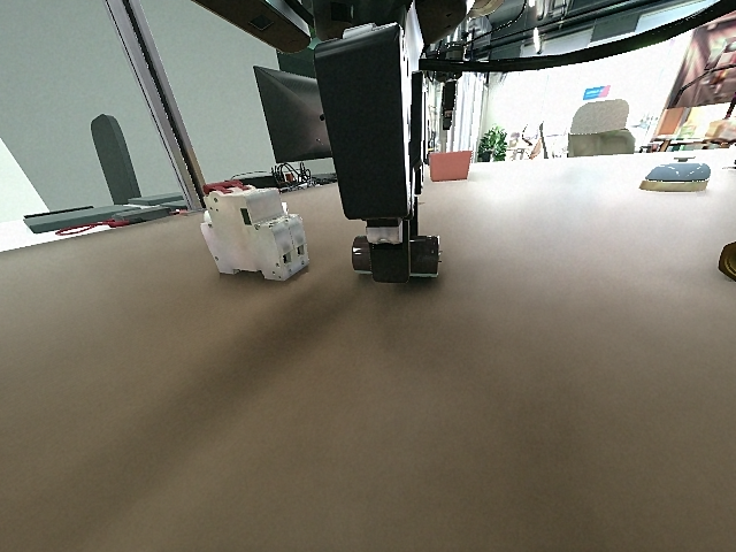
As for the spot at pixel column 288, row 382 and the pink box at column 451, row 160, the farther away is the pink box at column 451, row 160.
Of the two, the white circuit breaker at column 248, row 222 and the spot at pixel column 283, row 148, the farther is the spot at pixel column 283, row 148.
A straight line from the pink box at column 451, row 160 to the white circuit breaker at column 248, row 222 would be 24 in long.
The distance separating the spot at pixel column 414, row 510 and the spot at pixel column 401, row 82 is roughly 5 in.
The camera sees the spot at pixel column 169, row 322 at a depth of 6 in.
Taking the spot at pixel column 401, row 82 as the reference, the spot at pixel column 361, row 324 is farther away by 2 in.
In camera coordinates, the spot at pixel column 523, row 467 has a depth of 3 in.
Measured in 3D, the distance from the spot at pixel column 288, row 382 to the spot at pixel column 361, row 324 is 2 in.
